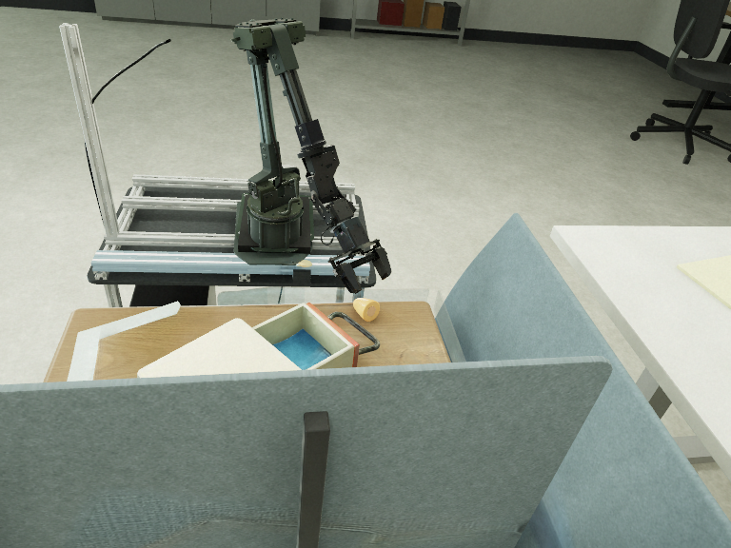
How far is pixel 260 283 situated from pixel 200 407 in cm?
58.2

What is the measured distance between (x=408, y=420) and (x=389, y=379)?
61 millimetres

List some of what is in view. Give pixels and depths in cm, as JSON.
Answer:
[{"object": "rounded cone", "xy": [372, 307], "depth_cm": 89.2}, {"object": "drawer", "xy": [323, 323], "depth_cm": 76.4}]

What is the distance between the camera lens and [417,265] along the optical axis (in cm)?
217.8

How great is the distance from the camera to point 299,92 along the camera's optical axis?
835 mm

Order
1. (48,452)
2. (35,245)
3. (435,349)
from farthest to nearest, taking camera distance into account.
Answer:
1. (35,245)
2. (435,349)
3. (48,452)

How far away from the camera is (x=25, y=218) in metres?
2.159

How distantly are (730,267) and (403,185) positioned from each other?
180.9 cm

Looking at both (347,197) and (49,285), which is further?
(49,285)

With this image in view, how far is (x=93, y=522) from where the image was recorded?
509 mm

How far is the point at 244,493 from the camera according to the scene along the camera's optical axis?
516mm

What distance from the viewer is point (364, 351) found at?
0.785 meters

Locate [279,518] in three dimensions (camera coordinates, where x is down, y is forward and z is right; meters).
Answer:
(0.249, 0.553, -0.088)

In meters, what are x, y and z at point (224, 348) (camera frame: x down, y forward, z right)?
(0.094, 0.684, -0.179)

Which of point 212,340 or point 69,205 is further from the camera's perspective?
point 69,205

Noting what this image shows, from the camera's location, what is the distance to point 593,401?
0.509m

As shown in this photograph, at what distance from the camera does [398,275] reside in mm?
2115

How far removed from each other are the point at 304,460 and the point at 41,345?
150.9cm
